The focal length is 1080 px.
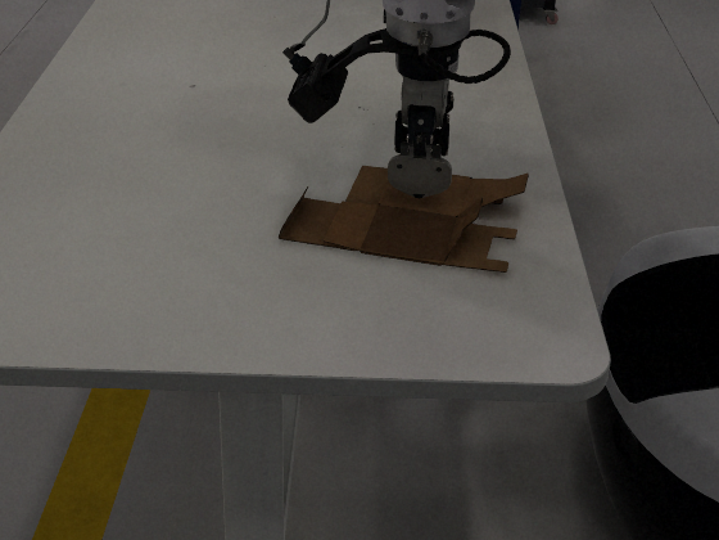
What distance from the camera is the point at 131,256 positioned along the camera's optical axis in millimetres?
965

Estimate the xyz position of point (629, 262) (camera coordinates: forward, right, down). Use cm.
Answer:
(168.5, 42.5, -1.2)

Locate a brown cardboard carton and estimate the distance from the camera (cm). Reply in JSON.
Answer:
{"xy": [392, 214], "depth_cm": 102.1}

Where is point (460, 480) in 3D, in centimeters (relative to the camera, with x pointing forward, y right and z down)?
(174.2, 16.0, 32.9)

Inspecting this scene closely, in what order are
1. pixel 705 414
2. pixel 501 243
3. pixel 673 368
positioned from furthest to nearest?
pixel 673 368 → pixel 705 414 → pixel 501 243

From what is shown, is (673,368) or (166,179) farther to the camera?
(673,368)

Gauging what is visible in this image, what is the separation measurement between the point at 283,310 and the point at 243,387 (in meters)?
0.09

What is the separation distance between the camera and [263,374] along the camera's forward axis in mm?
836

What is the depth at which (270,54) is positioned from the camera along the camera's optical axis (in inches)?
53.44

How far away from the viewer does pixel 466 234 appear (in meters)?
1.00

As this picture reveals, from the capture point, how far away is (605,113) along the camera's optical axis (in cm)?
285.9

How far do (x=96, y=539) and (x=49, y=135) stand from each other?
71.3cm

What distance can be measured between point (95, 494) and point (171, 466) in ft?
0.40

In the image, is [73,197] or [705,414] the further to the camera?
[705,414]

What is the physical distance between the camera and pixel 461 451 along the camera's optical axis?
1793 mm

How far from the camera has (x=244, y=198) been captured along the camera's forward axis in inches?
41.50

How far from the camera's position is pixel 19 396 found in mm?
1875

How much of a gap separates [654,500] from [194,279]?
2.619ft
